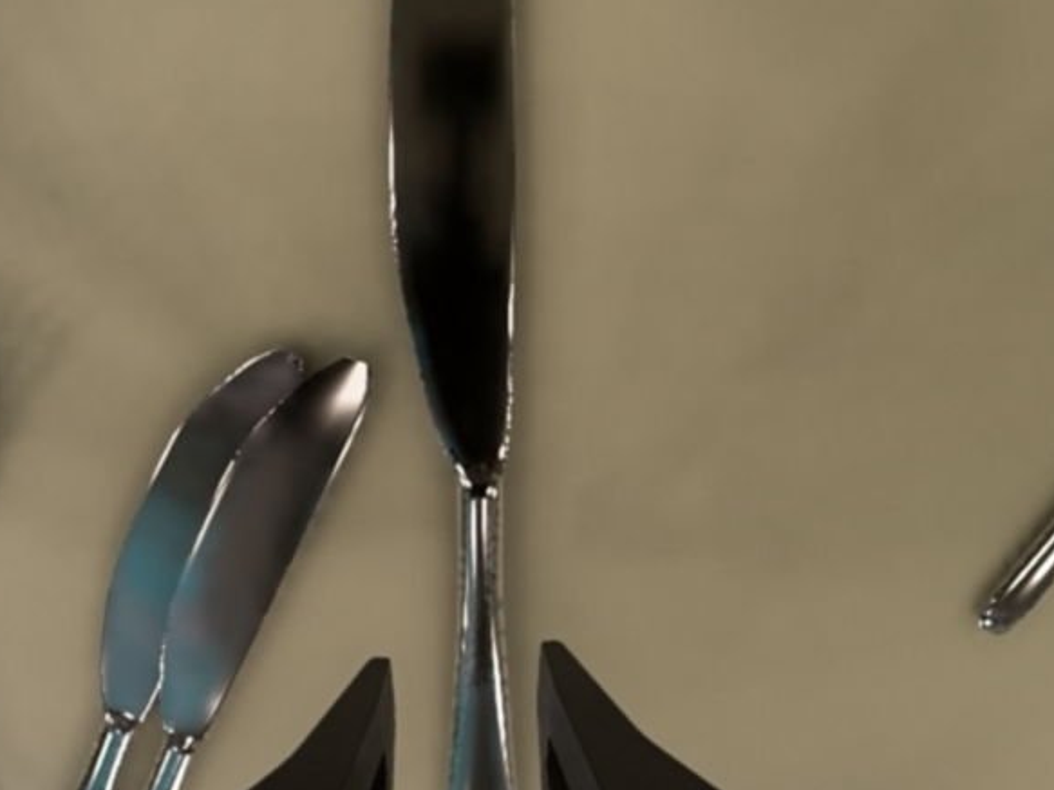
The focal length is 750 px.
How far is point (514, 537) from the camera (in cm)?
14.2
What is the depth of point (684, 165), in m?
0.113
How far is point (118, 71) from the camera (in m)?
0.105
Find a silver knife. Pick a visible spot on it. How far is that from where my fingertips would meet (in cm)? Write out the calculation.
Where the fingertips would meet: at (465, 678), depth ≈ 11.2 cm
Silver knife: at (452, 4), depth ≈ 9.9 cm
Ahead = object depth - fingertip depth = 9.9 - 11.2 = -1.3 cm
Right of the fingertips ≈ -0.2 cm
Down from the fingertips ≈ -10.2 cm
Total distance = sqrt(ahead^2 + right^2 + down^2) = sqrt((-1.3)^2 + (-0.2)^2 + (-10.2)^2) = 10.3 cm
